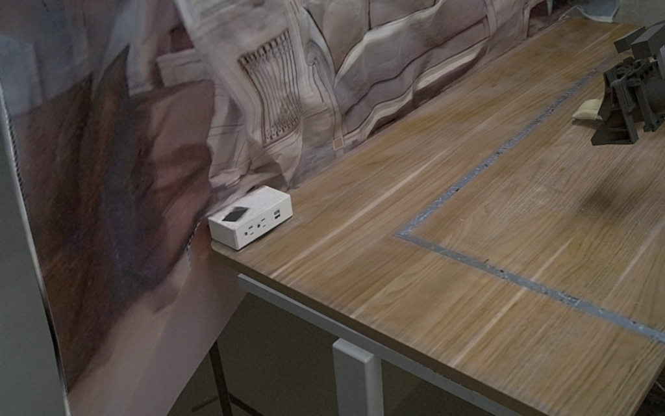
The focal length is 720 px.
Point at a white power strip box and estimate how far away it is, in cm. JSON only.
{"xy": [243, 230], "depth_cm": 124.1}
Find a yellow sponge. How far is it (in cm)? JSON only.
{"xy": [591, 105], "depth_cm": 155.4}
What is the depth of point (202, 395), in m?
2.152
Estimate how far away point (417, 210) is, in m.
1.321
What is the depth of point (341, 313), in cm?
109.3
